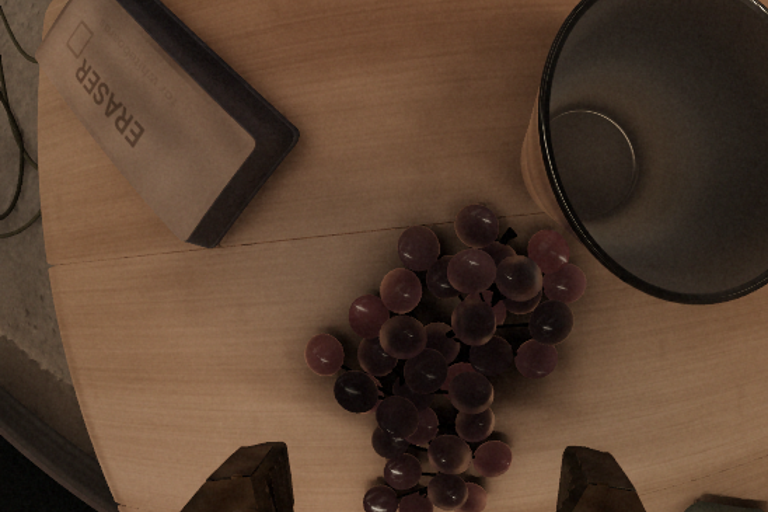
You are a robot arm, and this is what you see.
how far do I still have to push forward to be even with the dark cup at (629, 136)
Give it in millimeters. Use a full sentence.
To be level with the dark cup at (629, 136), the gripper must still advance 36 millimeters.

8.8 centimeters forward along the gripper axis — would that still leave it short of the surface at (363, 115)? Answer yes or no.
no

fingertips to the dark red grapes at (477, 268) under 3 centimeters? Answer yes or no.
no

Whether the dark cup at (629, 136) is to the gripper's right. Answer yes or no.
yes

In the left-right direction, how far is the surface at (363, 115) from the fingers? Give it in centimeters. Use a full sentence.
Compared with the fingertips, the surface at (363, 115) sits off to the side by 2.6 centimeters to the left.

